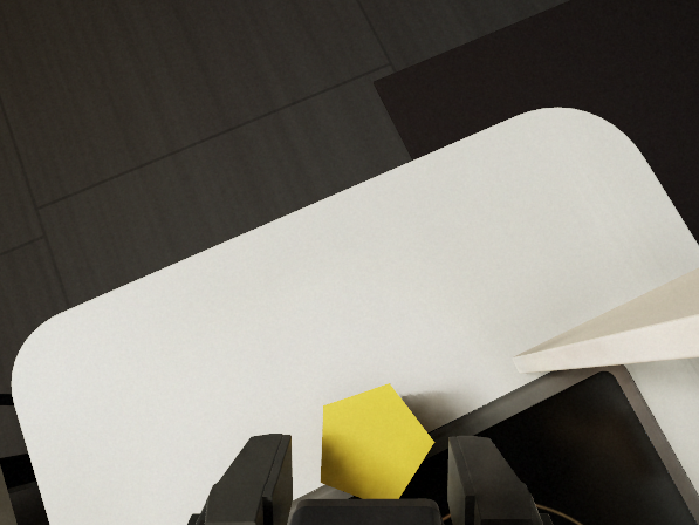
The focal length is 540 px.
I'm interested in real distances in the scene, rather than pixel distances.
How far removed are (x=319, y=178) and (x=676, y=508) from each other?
70.0 cm

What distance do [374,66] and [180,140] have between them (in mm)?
333

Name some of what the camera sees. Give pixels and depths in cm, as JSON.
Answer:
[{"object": "yellow block", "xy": [375, 438], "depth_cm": 18.1}]

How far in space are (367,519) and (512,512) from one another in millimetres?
48

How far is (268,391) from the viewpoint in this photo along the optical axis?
22.8cm

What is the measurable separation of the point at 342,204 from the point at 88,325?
0.398ft

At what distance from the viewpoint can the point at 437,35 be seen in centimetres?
89.2

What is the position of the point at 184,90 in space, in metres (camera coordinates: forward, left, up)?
(0.892, 0.266, 0.278)

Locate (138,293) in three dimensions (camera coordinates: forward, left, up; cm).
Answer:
(24.1, 9.1, -1.3)

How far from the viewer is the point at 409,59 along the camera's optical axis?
34.83 inches

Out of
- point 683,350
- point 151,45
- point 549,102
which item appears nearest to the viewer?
point 683,350

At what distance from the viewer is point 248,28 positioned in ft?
2.996

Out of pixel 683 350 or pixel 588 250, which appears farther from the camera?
pixel 588 250

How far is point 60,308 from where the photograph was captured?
81.9 cm

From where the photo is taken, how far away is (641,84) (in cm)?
84.6

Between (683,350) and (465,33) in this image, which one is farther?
(465,33)

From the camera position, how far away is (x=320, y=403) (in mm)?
226

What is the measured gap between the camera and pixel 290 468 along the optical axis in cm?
16.9
